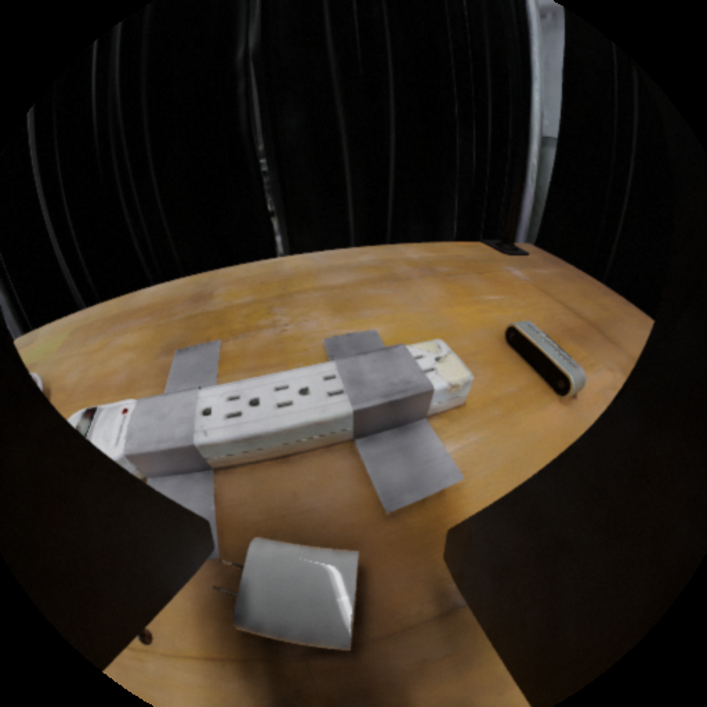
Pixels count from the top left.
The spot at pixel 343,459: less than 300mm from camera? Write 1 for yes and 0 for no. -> 1
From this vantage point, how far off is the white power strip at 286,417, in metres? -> 0.136m
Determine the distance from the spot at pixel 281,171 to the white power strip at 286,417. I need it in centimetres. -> 36.8cm
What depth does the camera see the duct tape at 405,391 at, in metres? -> 0.147m
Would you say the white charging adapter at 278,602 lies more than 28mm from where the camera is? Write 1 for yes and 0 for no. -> 1
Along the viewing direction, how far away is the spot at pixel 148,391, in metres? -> 0.185m
